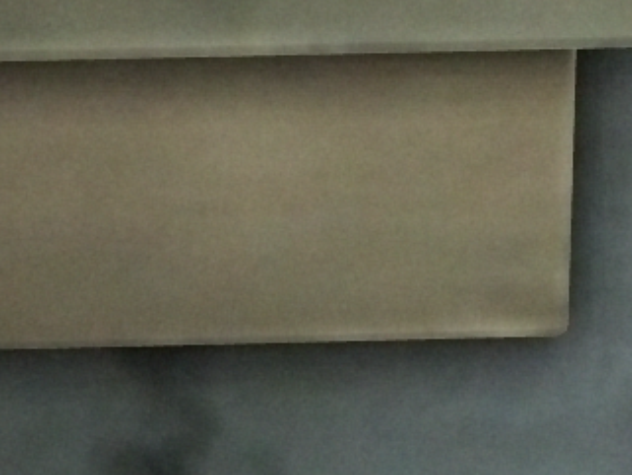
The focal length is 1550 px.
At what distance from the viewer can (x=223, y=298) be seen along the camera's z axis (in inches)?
4.72

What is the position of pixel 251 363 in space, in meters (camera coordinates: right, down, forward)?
(-0.006, 0.011, 0.138)

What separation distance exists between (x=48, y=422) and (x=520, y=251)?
0.05 metres

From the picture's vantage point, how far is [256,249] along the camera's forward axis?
0.12m

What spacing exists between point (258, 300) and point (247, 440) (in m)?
0.02

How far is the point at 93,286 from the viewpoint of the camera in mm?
119

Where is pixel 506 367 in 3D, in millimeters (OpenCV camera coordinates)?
(17, 11, 139)

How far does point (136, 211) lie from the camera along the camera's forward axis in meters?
0.12

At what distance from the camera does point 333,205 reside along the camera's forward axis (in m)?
0.12

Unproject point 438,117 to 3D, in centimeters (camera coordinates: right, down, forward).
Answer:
(0.9, -0.9, 11.7)

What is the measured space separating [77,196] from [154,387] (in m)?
0.03

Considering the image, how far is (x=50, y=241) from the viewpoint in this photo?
4.65 inches

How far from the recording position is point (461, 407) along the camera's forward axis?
0.14 meters

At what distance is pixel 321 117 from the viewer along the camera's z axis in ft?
0.38

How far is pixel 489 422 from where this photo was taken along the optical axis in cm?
14.0
